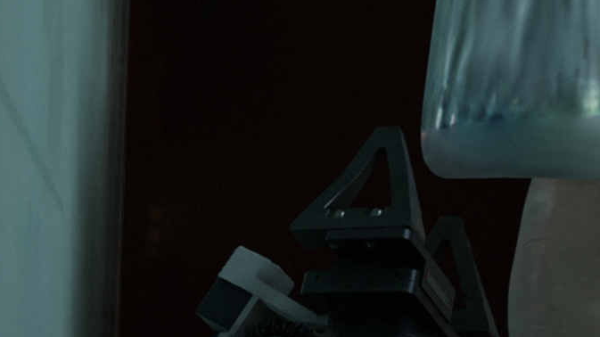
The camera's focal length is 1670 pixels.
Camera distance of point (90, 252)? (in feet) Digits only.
3.9
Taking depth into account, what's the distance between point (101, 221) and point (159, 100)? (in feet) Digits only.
0.6
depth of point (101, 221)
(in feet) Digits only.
4.1
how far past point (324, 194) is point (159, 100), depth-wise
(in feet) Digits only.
1.7
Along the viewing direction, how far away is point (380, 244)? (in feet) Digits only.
2.8
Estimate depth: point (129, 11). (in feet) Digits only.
4.6
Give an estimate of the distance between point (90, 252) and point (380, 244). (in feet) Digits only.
1.2
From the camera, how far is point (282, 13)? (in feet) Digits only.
4.7
